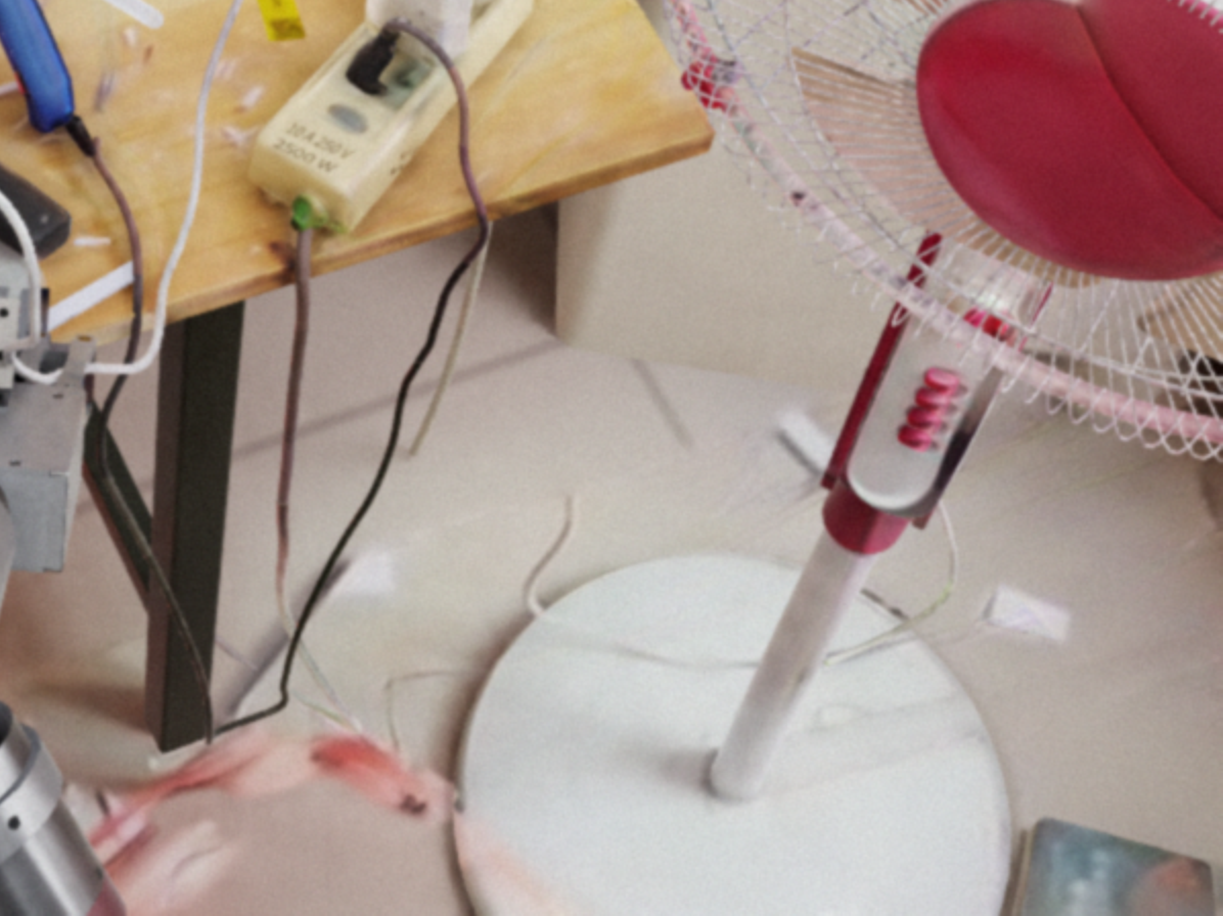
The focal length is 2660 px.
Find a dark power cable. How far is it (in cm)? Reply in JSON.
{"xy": [244, 720], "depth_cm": 155.0}
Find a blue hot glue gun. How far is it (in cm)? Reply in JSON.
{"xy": [31, 62], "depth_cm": 118.2}
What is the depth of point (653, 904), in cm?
178.0
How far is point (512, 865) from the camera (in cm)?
179.5
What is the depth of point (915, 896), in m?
1.810
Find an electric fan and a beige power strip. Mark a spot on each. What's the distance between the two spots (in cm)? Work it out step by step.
Electric fan: at (1042, 162), depth ≈ 98.3 cm
Beige power strip: at (387, 109), depth ≈ 120.0 cm
Difference in the image plane ≈ 25.1 cm
Depth difference = 120.0 − 98.3 = 21.7 cm
Total distance = √(difference in the image plane² + depth difference²) = √(25.1² + 21.7²) = 33.2 cm
